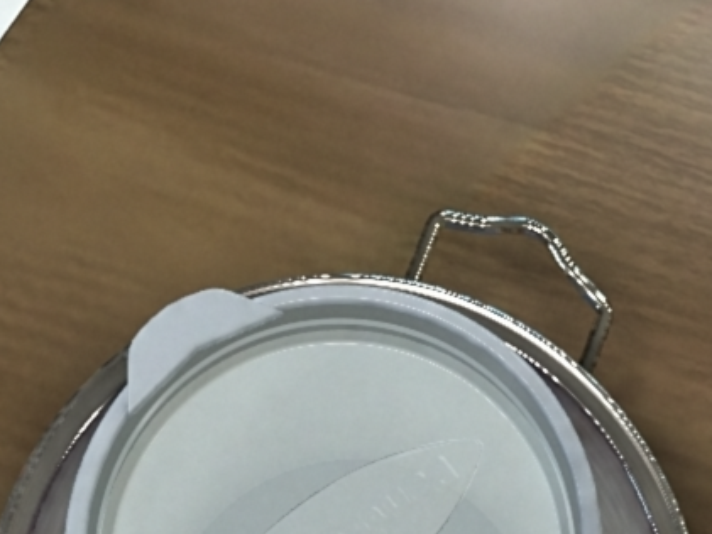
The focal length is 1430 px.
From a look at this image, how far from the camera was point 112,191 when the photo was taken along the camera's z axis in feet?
0.880

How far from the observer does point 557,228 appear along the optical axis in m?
0.264

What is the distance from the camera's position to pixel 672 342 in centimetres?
25.3

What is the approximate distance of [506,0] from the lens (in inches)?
11.49

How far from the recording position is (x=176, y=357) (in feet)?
0.609

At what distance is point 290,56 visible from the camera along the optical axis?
0.284 metres

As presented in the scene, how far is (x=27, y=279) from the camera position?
0.849 feet

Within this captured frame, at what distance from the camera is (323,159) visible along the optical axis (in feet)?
0.892

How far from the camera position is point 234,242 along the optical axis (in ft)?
0.862
